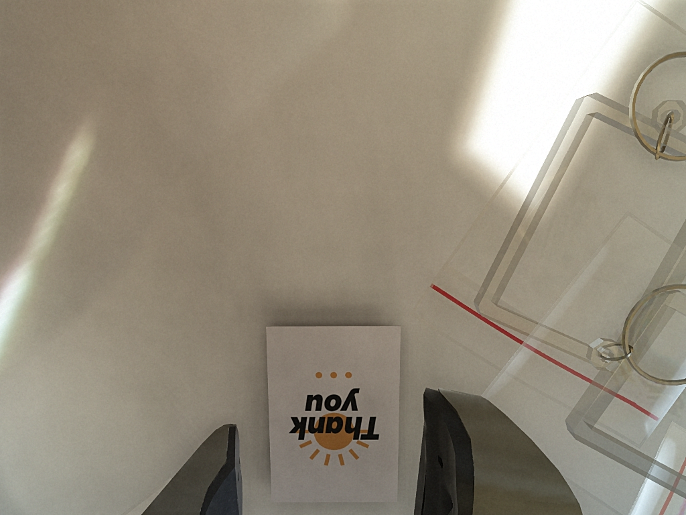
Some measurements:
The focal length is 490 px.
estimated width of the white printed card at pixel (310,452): 3.6 cm
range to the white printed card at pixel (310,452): 13.9 cm
